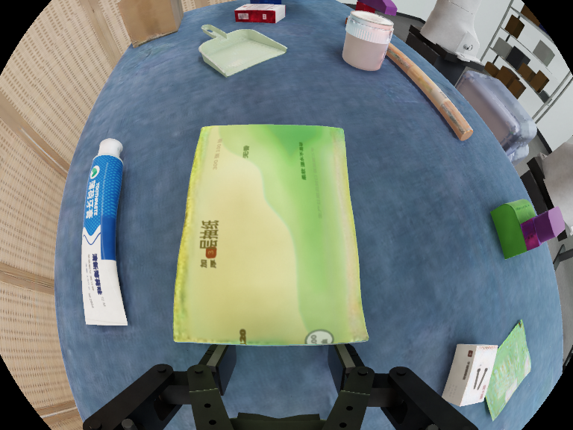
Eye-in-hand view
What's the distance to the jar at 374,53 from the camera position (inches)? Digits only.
10
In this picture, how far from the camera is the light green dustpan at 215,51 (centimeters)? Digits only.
30
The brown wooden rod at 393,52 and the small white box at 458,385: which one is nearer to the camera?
small white box
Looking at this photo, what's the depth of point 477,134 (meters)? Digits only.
0.24
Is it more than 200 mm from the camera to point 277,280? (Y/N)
N.
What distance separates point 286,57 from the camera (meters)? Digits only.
0.29
